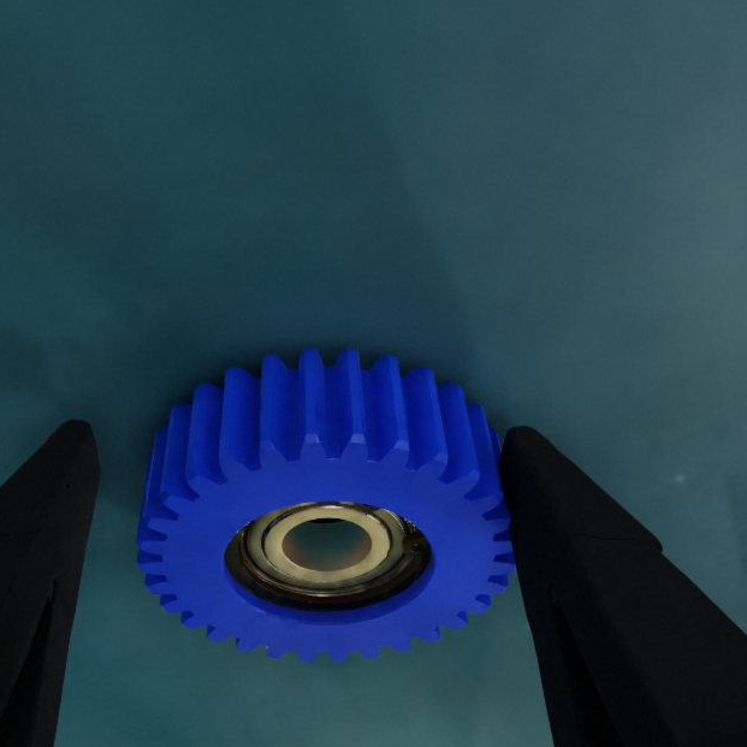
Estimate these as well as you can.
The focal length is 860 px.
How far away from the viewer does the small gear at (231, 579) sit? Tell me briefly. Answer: The z-distance from the camera to the small gear at (231, 579) is 14.9 cm.
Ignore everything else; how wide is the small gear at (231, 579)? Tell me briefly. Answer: The width of the small gear at (231, 579) is 5.6 cm.
